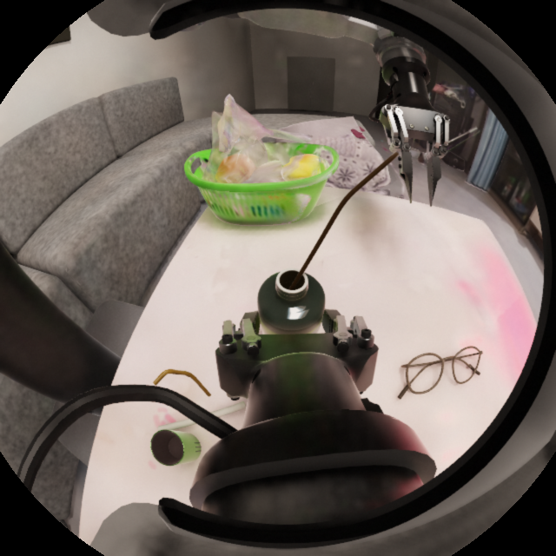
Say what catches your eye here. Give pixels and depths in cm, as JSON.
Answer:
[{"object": "dark brown wire", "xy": [373, 174], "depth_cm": 12.8}, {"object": "green plastic basket", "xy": [243, 196], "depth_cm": 33.2}, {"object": "clear plastic bag", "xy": [233, 164], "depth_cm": 32.1}, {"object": "eyeglasses", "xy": [437, 361], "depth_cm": 21.6}, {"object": "green cylindrical container", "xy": [185, 447], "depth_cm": 14.6}]

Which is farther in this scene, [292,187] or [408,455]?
[292,187]

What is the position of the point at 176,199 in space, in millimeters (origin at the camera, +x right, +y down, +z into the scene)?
(-496, -386, 986)

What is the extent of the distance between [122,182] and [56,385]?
0.855m

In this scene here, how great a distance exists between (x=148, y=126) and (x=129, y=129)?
0.643ft

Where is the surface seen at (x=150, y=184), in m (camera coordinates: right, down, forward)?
(-0.525, -0.386, 0.775)

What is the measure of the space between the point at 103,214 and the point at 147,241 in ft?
0.832

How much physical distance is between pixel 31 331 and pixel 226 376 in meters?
0.240

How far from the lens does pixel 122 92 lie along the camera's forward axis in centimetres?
82.3

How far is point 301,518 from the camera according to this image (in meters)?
0.021

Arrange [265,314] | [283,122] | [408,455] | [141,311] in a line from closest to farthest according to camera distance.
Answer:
1. [408,455]
2. [265,314]
3. [141,311]
4. [283,122]

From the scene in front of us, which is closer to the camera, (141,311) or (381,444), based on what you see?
(381,444)

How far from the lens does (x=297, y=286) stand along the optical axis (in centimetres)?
22.1

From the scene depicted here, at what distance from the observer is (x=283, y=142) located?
0.416 meters

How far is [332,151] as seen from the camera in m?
0.348

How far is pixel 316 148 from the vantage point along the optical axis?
0.392m

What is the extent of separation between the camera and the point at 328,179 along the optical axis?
0.989m

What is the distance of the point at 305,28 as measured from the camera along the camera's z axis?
0.628 ft
